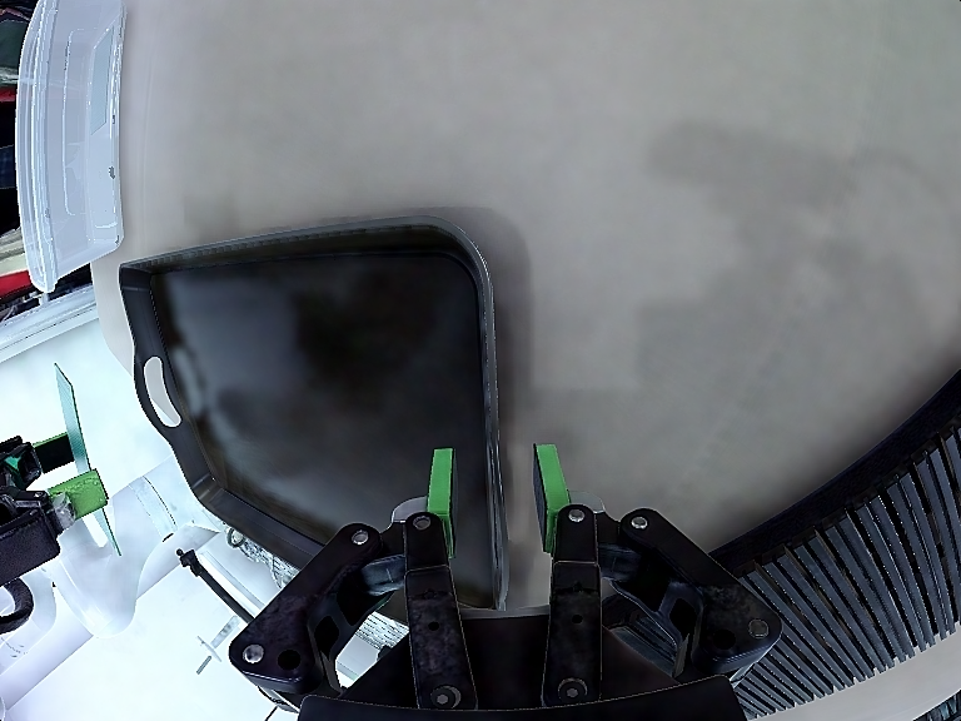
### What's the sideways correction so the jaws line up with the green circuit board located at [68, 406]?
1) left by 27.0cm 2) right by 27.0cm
1

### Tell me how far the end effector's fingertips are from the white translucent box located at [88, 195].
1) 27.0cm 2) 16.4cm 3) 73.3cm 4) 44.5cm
4

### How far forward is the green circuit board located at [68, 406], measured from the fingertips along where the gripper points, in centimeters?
1.4cm.

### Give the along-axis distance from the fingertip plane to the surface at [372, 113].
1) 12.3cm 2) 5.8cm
2

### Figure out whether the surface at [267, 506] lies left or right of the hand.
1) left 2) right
1

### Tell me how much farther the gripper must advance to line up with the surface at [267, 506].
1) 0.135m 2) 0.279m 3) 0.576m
1

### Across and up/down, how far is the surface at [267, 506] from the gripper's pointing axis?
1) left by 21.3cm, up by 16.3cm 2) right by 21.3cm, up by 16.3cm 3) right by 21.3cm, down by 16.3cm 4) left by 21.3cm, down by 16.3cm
4

